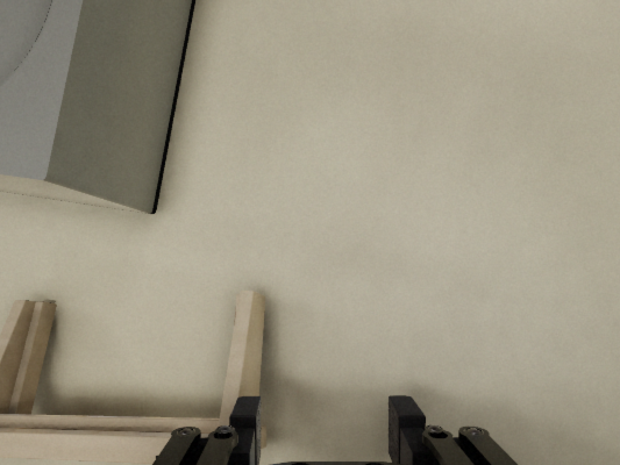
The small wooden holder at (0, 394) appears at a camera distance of 0.20 meters.
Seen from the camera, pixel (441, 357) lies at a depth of 0.19 meters.
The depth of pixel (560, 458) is 0.18 meters.
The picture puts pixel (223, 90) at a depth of 0.22 meters.
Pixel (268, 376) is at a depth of 0.20 meters.
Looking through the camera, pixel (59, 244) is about 0.23 meters away.
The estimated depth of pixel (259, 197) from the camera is 0.21 meters.
